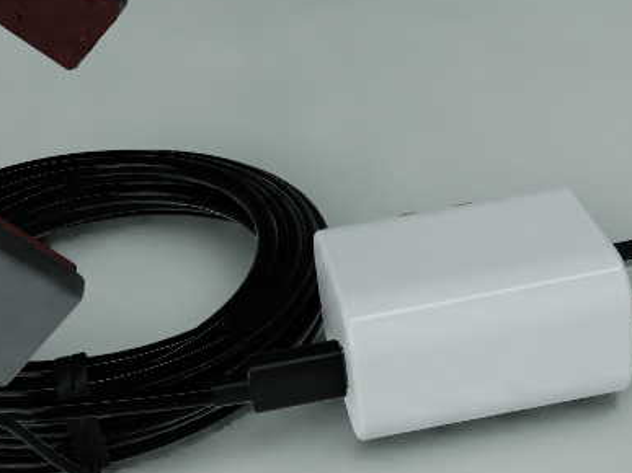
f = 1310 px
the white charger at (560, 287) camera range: 0.22 m
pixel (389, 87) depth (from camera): 0.36 m
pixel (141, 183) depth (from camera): 0.30 m
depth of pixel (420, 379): 0.22 m
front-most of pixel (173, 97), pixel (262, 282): pixel (262, 282)
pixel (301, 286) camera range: 0.25 m
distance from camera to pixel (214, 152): 0.33 m
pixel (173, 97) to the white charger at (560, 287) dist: 0.17 m
